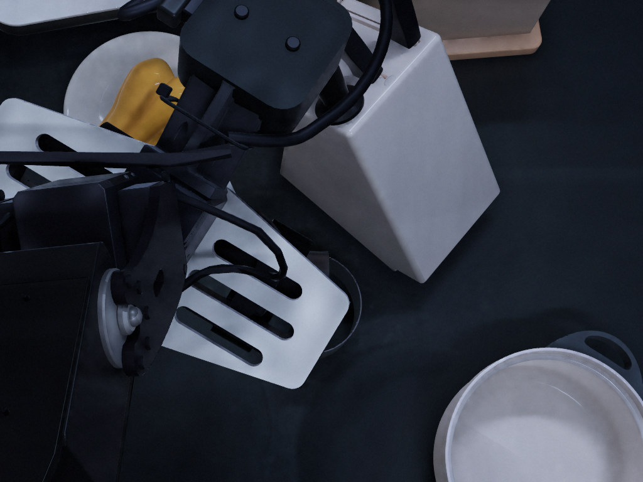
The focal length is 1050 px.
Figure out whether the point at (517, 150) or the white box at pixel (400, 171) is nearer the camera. the white box at pixel (400, 171)
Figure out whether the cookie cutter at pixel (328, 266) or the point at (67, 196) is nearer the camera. the point at (67, 196)
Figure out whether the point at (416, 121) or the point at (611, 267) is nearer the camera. the point at (416, 121)
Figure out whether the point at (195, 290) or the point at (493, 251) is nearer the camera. the point at (195, 290)
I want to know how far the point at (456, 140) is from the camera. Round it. around 55 centimetres
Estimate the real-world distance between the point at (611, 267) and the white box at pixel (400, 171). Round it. around 17 centimetres
